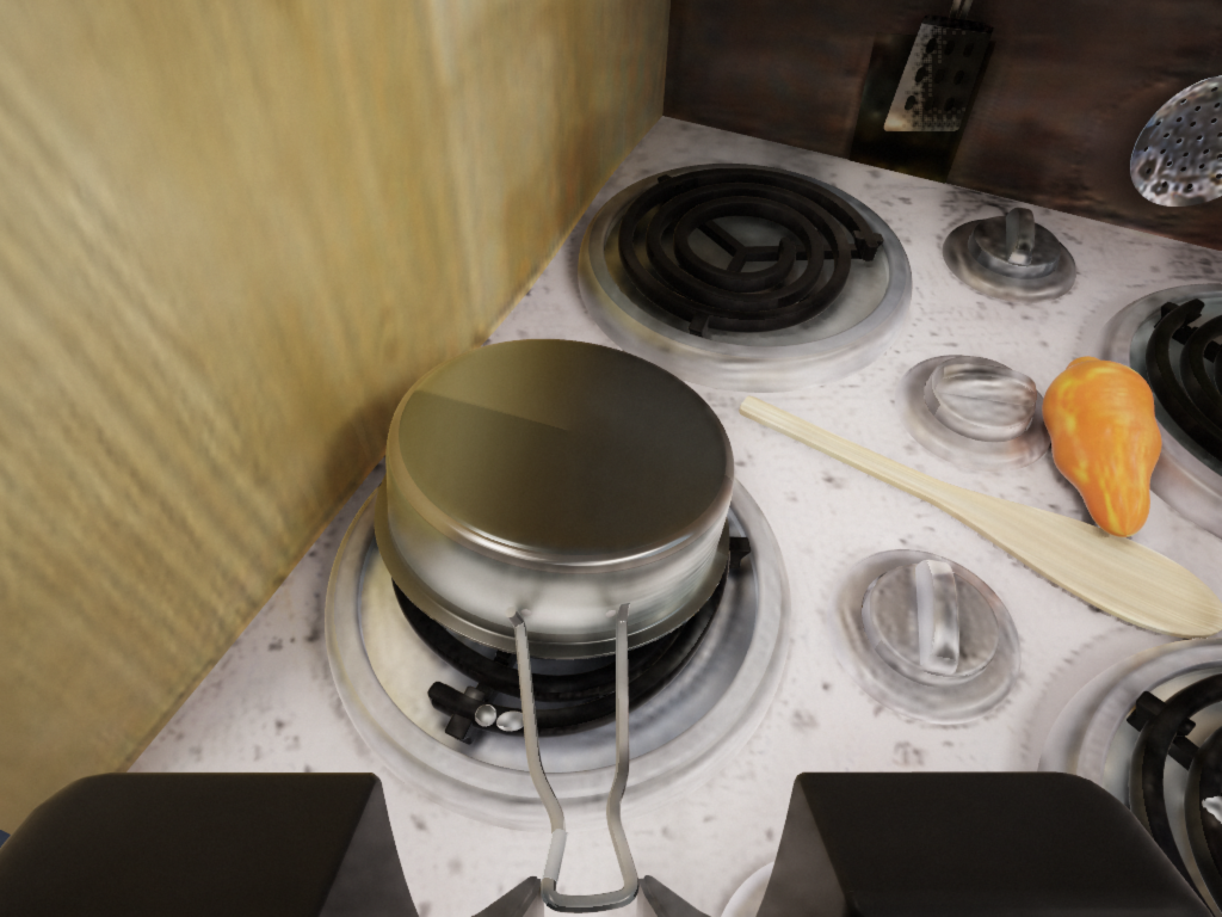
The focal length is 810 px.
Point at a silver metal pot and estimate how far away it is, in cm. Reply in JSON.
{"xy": [576, 497], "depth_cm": 18.7}
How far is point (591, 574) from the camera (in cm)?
17.5
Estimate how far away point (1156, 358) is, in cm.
28.1
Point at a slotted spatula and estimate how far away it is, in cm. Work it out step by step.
Location: (955, 30)
Opposite edges: (908, 58), (974, 81)
Size in the image = √((974 - 908)² + (81 - 58)²) = 70 px
True size ≈ 2.8 cm
Depth = focal length × true size / size in the image = 810 × 2.8 / 70 = 32.4 cm
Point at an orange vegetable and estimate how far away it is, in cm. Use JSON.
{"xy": [1086, 405], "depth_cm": 25.4}
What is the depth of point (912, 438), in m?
0.280
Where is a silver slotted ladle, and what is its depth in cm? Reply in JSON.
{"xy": [1198, 96], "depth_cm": 30.2}
